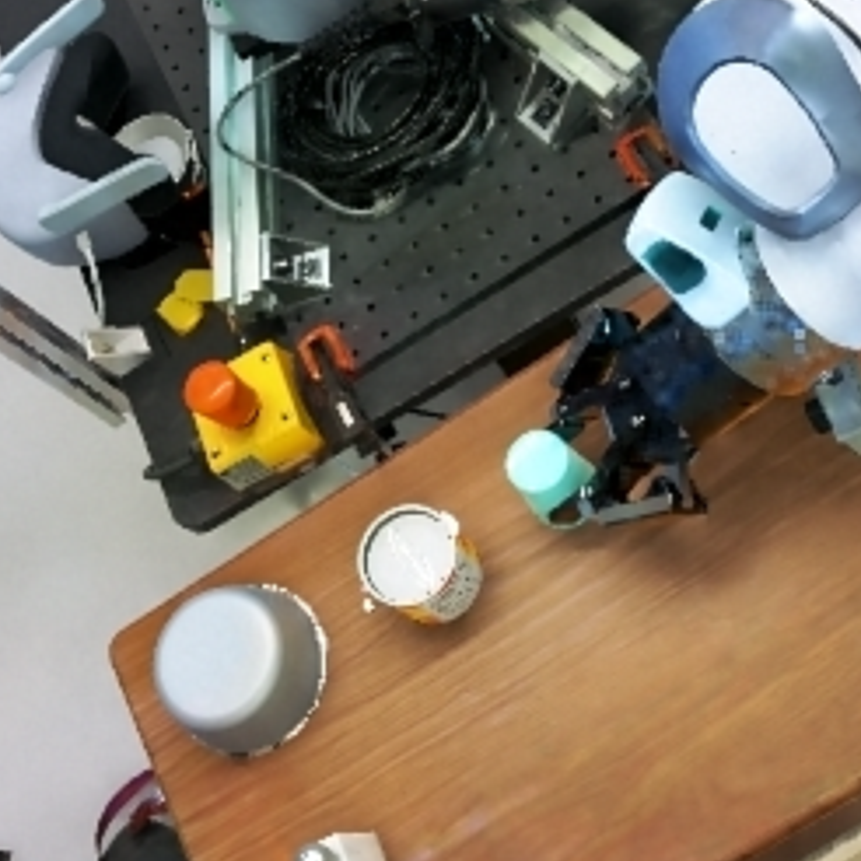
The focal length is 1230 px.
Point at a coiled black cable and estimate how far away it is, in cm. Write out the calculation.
Location: (330, 169)
Opposite edges: (283, 155), (482, 68)
Size in pixels = sqrt((482 - 283)^2 + (155 - 68)^2) = 217 px
Real size ≈ 16.0 cm
Depth = focal length * real size / size in pixels = 1230 * 16.0 / 217 = 90.7 cm
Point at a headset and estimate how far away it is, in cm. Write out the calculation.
Location: (57, 197)
Opposite edges: (9, 56), (145, 265)
Size in pixels = sqrt((145 - 9)^2 + (265 - 56)^2) = 249 px
Real size ≈ 19.7 cm
Depth = focal length * real size / size in pixels = 1230 * 19.7 / 249 = 97.3 cm
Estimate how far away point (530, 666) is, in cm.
77.8
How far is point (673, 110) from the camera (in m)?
0.56
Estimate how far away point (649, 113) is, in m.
0.86
